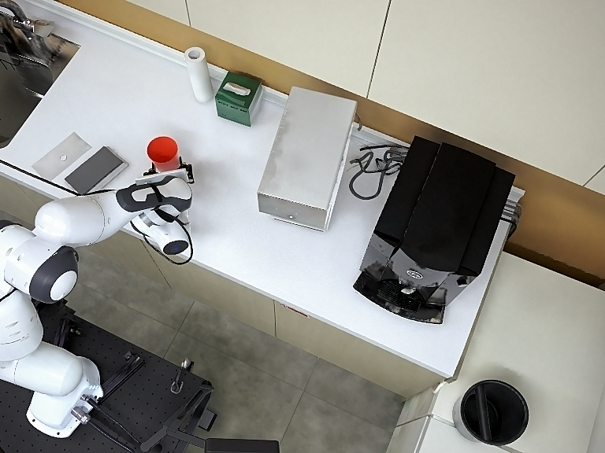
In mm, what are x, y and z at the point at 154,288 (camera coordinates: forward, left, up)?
(2637, 645, -270)

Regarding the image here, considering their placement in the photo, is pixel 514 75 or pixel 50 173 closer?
pixel 514 75

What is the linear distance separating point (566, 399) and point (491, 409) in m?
0.237

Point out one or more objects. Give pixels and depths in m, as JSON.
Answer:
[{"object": "green tissue box", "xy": [228, 105], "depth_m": 1.887}, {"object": "round black container", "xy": [502, 414], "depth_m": 1.741}, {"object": "silver rectangular box", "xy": [285, 179], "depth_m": 1.475}, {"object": "black coffee machine", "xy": [420, 233], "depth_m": 1.479}, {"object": "dark grey rectangular slab", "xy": [94, 178], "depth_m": 1.858}]

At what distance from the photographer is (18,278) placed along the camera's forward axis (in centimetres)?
117.4

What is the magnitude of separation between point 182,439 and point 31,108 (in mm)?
1389

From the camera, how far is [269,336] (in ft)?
8.448

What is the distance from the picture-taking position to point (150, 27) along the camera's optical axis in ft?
6.503

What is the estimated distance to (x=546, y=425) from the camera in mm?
1779

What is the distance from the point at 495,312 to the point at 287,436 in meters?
1.028

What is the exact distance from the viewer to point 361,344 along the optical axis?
1893mm

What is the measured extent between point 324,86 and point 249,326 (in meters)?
1.172

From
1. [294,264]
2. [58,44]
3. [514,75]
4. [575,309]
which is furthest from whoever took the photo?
[58,44]

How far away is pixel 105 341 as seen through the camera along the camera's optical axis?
71.24 inches

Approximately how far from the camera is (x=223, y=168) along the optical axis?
6.264 ft

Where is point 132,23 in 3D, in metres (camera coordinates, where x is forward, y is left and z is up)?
(2.003, 0.563, 0.676)

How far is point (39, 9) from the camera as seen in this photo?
6.944 ft

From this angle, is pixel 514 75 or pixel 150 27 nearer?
pixel 514 75
